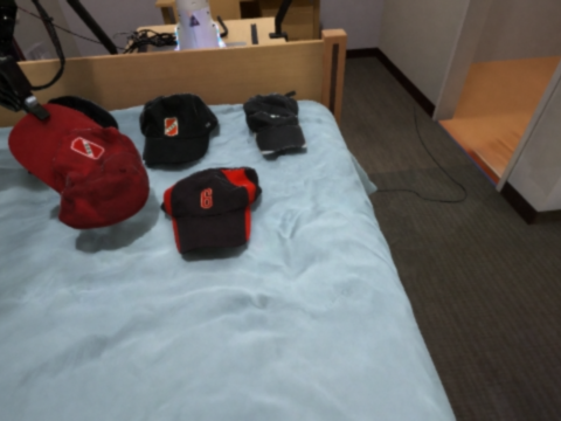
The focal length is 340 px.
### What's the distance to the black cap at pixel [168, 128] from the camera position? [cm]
87.7

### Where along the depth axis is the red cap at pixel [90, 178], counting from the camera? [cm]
60.2

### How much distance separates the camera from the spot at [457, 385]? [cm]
118.1

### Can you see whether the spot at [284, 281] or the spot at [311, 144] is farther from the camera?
spot at [311, 144]

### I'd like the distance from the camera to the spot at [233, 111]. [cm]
100.6

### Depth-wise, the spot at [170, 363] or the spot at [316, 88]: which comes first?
spot at [170, 363]

